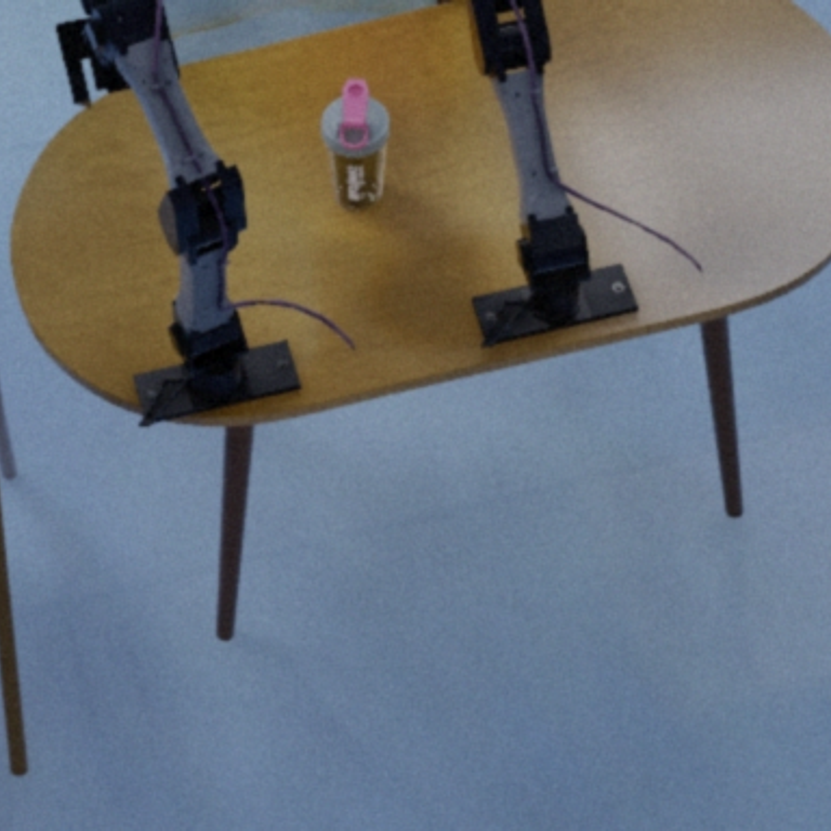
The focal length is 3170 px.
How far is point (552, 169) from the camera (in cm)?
407.6
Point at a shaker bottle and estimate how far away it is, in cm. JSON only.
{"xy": [349, 185], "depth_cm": 422.4}
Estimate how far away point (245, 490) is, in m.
4.445
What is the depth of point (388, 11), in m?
4.691
